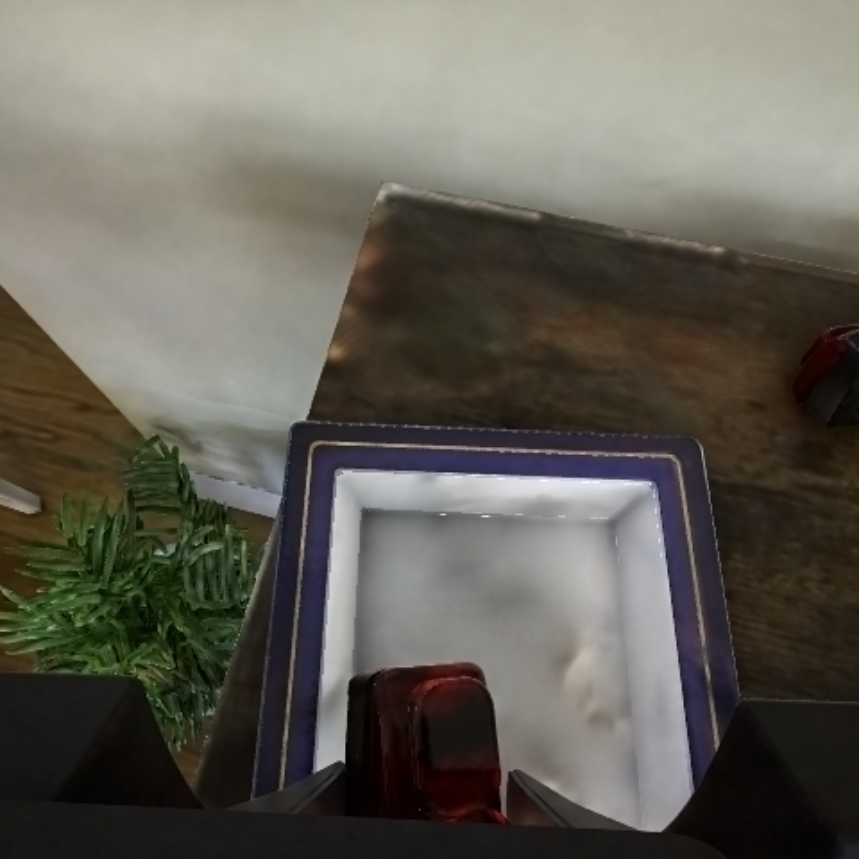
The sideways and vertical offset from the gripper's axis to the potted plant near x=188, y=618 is 20 centimeters to the left and 23 centimeters down.
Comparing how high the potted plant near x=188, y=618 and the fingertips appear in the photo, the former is higher.
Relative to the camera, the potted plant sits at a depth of 55 centimeters.
